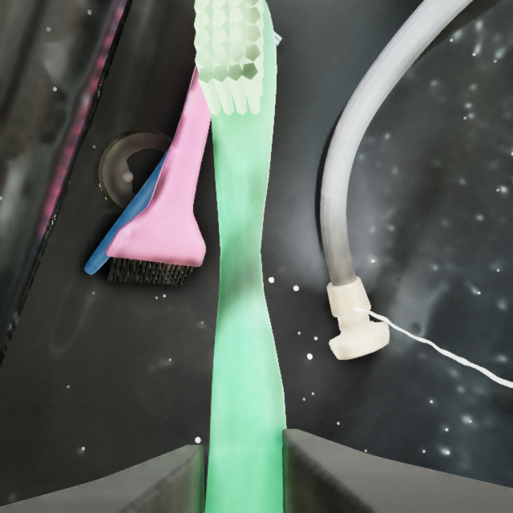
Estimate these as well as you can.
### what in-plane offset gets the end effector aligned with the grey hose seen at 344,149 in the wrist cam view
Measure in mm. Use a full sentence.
The lateral and vertical move bringing the gripper in line with the grey hose seen at 344,149 is 52 mm to the right and 65 mm up.

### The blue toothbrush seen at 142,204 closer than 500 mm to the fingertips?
yes

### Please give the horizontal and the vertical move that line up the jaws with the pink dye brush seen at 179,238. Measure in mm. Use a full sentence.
To aim the arm at the pink dye brush seen at 179,238, jog it 45 mm to the left and 13 mm up.

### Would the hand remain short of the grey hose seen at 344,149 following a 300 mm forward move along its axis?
no

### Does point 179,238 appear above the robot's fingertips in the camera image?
Yes.

